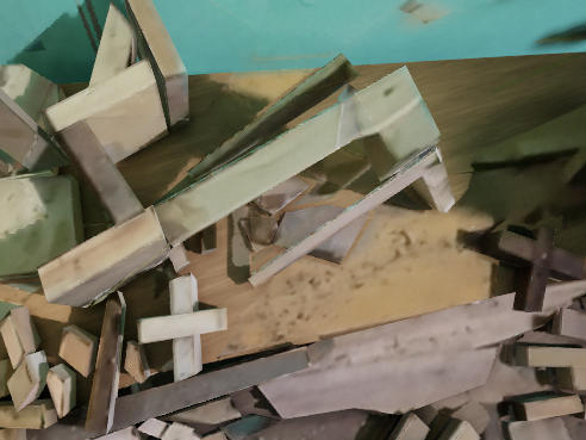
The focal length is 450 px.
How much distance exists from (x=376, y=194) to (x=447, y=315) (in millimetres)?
217

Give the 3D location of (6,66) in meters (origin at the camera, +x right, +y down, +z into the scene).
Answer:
(-0.260, -0.140, 0.401)

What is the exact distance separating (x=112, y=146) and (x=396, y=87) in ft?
0.801

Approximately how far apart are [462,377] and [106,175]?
0.398m

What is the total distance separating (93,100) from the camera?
335 mm

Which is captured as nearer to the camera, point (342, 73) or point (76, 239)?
point (342, 73)

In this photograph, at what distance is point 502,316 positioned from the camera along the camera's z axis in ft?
1.664

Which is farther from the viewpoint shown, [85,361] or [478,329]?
[478,329]

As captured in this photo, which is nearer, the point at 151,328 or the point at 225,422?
the point at 151,328

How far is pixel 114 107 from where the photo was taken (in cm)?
34.4

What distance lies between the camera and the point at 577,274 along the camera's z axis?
18.25 inches

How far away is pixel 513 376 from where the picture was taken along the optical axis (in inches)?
19.66

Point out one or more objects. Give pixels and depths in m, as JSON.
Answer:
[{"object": "loose board", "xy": [216, 382], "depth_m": 0.390}, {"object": "small wood offcut", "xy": [139, 364], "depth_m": 0.367}]

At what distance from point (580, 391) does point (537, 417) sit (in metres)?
0.078

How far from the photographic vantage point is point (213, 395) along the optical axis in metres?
0.387

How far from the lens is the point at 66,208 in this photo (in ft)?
1.266

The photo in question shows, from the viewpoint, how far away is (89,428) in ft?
1.096

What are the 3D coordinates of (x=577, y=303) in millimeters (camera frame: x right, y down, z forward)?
(328, 97, 540)
